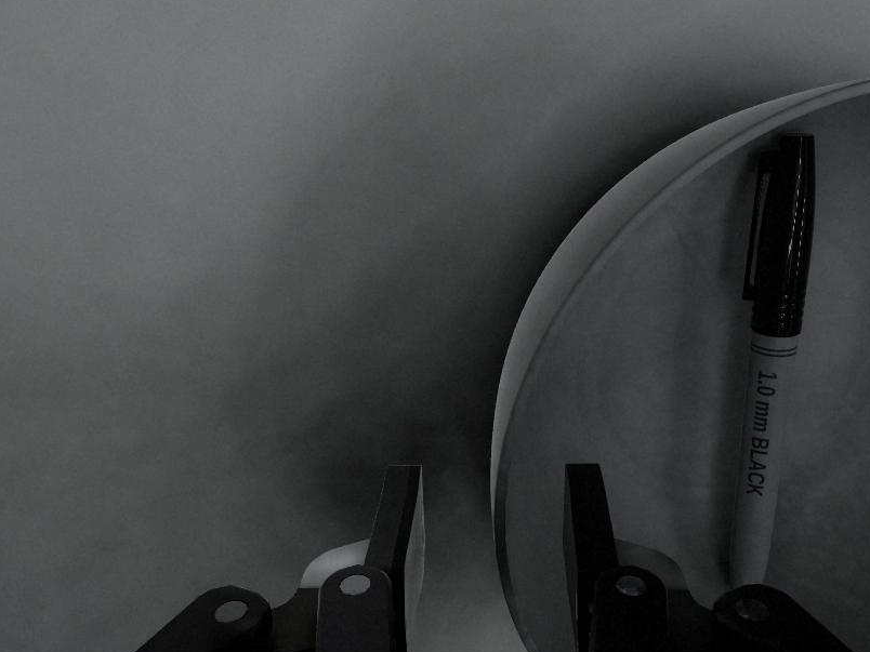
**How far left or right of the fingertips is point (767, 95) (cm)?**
Measured sideways from the fingers, the position of point (767, 95) is 7.3 centimetres to the right.

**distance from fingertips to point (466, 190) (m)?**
Right now, point (466, 190) is 0.079 metres from the gripper tips.

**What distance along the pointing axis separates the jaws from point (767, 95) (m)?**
Looking down the gripper's axis, the fingertips are behind point (767, 95) by 0.068 metres.

